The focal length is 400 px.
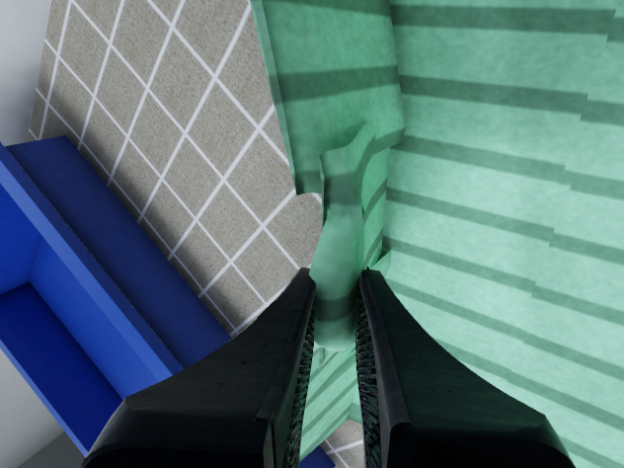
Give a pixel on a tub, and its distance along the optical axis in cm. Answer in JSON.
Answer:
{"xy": [73, 237], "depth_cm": 27.7}

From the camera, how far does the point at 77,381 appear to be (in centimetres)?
46.4

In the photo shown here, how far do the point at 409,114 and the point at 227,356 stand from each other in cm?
13.6

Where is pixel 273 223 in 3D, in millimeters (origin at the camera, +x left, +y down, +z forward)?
(23, -7, 249)

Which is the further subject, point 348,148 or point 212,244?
point 212,244

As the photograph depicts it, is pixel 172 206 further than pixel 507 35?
Yes

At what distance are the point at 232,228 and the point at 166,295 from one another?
3.29 inches

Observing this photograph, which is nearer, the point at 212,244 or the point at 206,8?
the point at 206,8

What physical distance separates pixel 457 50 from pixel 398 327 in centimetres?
11.9

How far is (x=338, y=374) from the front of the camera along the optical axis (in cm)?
22.1

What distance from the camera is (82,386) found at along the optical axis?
1.522ft

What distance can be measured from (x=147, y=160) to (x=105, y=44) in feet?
0.26

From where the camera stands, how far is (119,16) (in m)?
0.25

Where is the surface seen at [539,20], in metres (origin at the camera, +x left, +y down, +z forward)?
(-0.080, -0.075, 0.135)

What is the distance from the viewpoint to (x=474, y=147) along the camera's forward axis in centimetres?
16.2

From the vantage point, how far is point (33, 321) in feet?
1.54

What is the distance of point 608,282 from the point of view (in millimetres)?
155

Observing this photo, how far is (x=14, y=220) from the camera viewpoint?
368 millimetres
